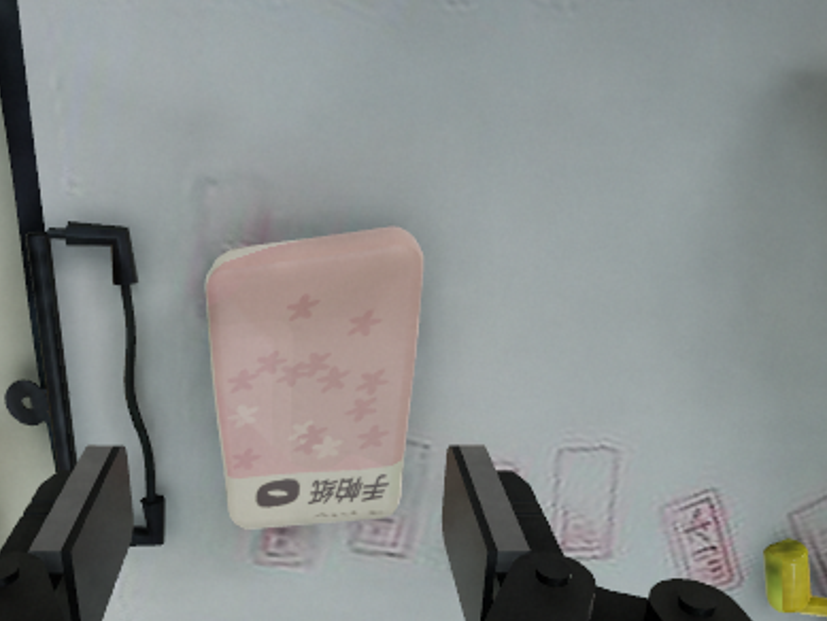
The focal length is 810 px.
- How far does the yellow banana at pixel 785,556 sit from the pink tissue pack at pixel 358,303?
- 6.2 inches
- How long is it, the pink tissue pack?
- 3.0 inches
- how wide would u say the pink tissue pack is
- 2.0 inches
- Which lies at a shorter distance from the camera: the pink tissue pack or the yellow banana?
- the pink tissue pack
